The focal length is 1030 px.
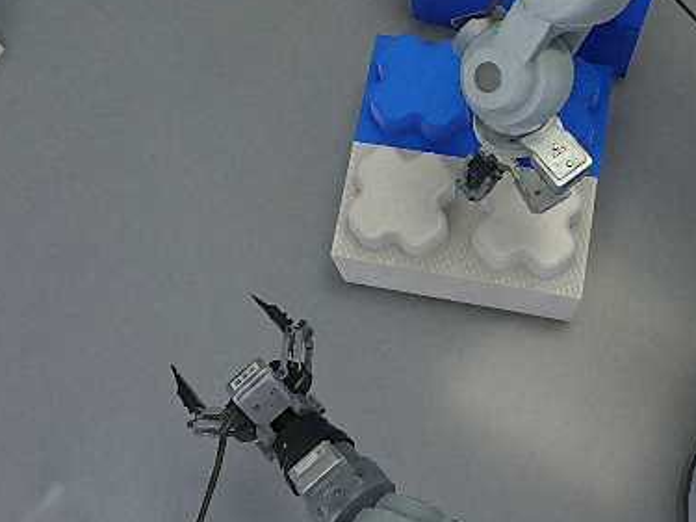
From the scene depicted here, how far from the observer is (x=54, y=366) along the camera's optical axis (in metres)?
1.417

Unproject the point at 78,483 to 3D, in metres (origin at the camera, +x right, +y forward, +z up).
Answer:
(-0.348, 1.378, -0.285)

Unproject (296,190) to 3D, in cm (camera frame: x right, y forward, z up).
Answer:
(-7.2, 143.6, 9.9)

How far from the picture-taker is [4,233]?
4.822 ft

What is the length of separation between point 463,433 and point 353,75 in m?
0.519

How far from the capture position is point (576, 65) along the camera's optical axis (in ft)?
3.996

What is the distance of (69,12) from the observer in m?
1.541

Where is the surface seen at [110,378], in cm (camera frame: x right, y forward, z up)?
(-31.6, 140.5, -15.4)

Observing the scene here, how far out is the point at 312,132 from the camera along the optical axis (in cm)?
145.3

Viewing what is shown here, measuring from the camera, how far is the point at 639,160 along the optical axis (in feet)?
4.566

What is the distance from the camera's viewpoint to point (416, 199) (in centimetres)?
120.4

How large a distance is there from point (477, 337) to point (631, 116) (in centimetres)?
37.4

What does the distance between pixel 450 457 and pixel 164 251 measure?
0.474 meters

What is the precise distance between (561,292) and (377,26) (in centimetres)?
50.5

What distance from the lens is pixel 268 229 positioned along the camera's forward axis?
4.685ft

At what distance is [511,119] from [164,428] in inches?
28.41

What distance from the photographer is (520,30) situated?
827 mm
